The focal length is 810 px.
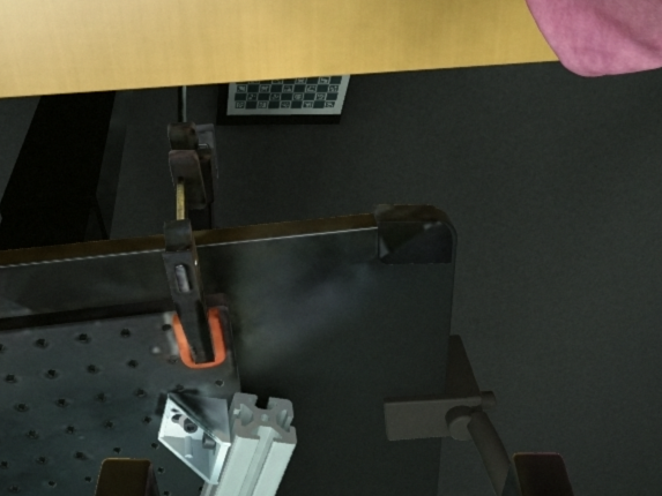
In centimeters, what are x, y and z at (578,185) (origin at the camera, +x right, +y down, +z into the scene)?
(44.9, -11.4, 149.1)

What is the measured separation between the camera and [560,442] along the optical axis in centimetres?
187.8

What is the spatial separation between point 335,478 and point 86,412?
0.197 m

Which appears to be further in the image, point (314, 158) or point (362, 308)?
point (314, 158)

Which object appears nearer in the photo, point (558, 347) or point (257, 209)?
point (257, 209)

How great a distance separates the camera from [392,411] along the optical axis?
566mm

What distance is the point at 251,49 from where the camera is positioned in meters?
0.501

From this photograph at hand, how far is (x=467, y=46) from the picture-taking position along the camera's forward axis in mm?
519

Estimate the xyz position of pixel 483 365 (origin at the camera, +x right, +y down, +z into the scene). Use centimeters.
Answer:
(32.1, 24.8, 171.0)

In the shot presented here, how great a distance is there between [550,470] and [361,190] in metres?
1.329

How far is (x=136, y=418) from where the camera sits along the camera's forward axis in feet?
1.738

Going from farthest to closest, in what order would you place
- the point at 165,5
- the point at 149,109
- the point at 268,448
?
the point at 149,109 > the point at 268,448 > the point at 165,5

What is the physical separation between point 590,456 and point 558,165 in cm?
81.5

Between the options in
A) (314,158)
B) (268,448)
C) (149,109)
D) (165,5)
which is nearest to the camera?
(165,5)

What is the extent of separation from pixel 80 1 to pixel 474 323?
1284 millimetres

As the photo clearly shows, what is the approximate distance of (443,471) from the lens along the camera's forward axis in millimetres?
1882

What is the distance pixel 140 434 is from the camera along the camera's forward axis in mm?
538

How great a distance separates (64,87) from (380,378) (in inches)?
11.04

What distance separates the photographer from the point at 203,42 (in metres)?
0.494

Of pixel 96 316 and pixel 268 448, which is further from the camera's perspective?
pixel 268 448

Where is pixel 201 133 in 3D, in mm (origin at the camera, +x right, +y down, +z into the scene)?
(-85, -75, 533)

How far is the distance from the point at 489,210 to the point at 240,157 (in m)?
0.467

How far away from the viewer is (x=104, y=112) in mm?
799
